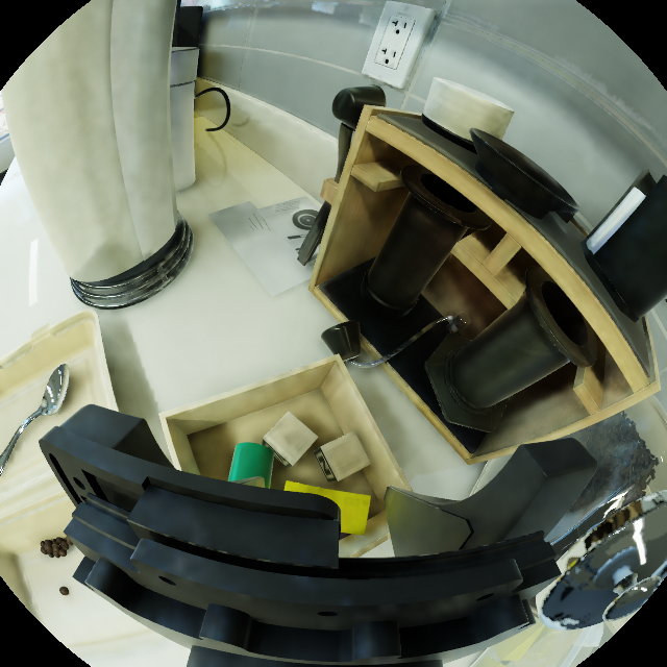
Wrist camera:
EE-frame delta to the paper towel holder @ 158,261: Left by 18 centimeters, then up by 12 centimeters, then forward by 15 centimeters.
left or right from the fingertips to the point at 132,83: Left.
lateral correction for the black round kitchenware @ 537,195: Right.
